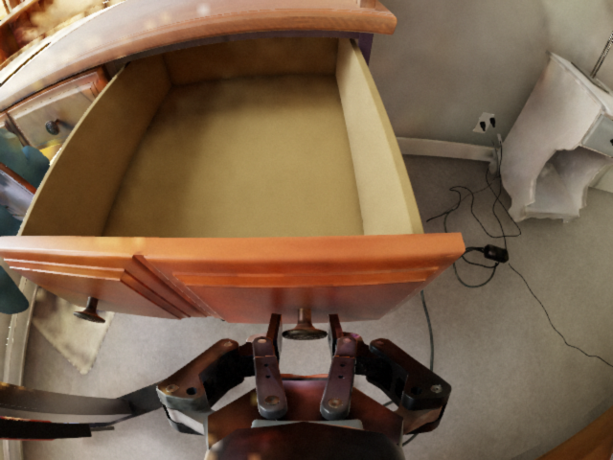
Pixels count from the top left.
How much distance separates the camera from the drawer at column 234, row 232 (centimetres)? Estimated at 28 centimetres.
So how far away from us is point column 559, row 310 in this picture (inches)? Approximately 31 inches.
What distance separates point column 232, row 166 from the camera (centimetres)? Depth: 33 centimetres.
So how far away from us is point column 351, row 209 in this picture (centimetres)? 30 centimetres from the camera.
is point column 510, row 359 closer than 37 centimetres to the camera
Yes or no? no
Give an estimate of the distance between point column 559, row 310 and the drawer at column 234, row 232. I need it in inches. Looks like 52 inches.
